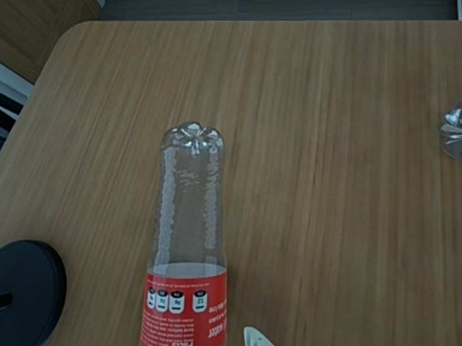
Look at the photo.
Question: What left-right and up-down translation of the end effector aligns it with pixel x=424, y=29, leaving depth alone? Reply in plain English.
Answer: Jog 0.228 m to the right and 0.261 m up.

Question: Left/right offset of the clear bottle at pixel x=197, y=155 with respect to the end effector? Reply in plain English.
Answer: 0.015 m to the left or so.

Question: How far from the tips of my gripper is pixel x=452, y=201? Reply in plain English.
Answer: My estimate: 0.221 m.

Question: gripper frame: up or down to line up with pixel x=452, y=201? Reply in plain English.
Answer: For pointing at pixel x=452, y=201, the required vertical shift in the gripper's own frame is up.

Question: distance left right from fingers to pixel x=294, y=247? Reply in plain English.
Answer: 0.072 m to the right to line up with pixel x=294, y=247.

